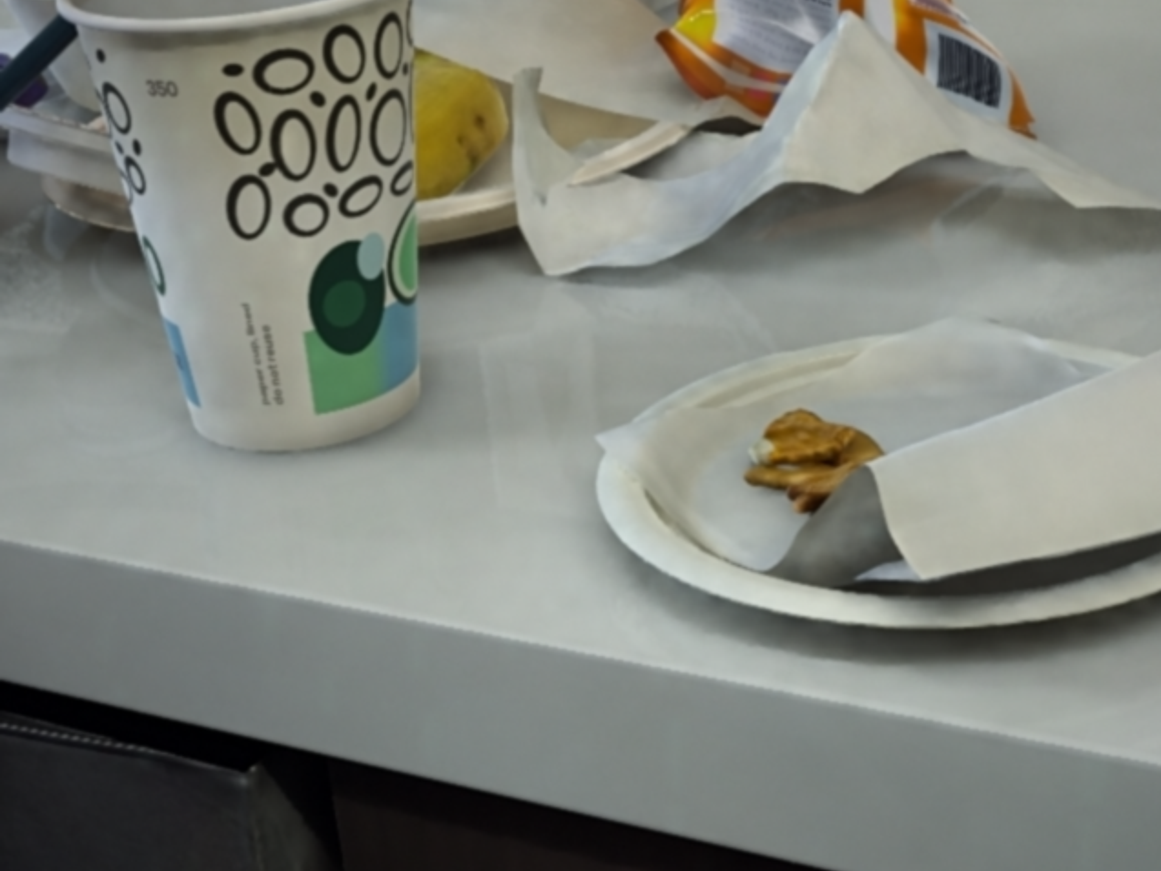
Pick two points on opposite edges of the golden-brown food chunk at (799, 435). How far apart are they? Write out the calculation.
Real size ≈ 2.2 cm
Endpoints: (758, 439), (854, 431)
Size in the image = √((854 − 758)² + (439 − 431)²) = 96 px
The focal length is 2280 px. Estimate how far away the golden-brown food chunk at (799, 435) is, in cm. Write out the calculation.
Depth = focal length × real size ÷ size in the image = 2280 × 2.2 ÷ 96 = 52.2 cm
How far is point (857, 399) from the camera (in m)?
0.561
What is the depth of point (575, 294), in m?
0.663
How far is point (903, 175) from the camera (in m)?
0.742
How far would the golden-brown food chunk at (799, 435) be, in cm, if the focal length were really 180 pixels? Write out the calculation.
Depth = focal length × real size ÷ size in the image = 180 × 2.2 ÷ 96 = 4.1 cm
